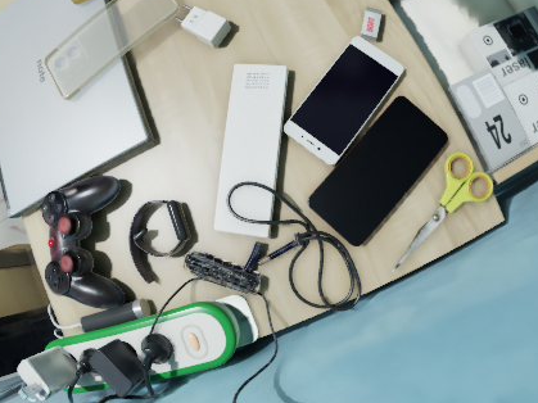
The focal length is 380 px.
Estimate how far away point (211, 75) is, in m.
0.43
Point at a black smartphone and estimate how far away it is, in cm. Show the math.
Location: (348, 207)
Endpoints: (352, 147), (405, 194)
Size in pixels = √((405 - 352)² + (194 - 147)²) = 71 px
True size ≈ 7.5 cm
Depth = focal length · true size / size in pixels = 380 · 7.5 / 71 = 40.1 cm
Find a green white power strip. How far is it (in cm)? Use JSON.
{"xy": [203, 339], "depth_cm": 36.7}
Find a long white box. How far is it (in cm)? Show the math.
Location: (256, 118)
Endpoints: (223, 146), (279, 152)
Size in pixels = √((279 - 223)² + (152 - 146)²) = 56 px
True size ≈ 6.1 cm
Depth = focal length · true size / size in pixels = 380 · 6.1 / 56 = 41.4 cm
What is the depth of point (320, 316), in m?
0.44
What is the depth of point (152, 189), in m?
0.43
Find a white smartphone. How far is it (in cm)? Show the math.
Location: (366, 87)
Endpoints: (319, 80), (369, 118)
Size in pixels = √((369 - 319)² + (118 - 80)²) = 63 px
True size ≈ 6.8 cm
Depth = focal length · true size / size in pixels = 380 · 6.8 / 63 = 41.0 cm
